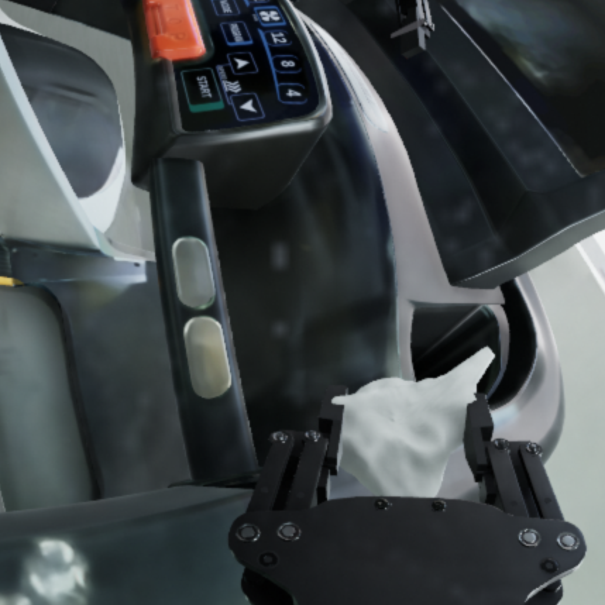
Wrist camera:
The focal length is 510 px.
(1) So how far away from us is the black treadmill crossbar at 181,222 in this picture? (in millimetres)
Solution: Roughly 326 mm
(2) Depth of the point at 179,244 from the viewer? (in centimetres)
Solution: Roughly 31.9 cm
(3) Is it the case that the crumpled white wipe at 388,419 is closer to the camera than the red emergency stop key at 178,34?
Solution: Yes
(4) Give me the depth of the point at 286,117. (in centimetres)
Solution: Roughly 36.5 cm
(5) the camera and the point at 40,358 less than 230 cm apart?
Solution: Yes
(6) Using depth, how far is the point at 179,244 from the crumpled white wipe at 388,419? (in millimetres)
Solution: Roughly 200 mm
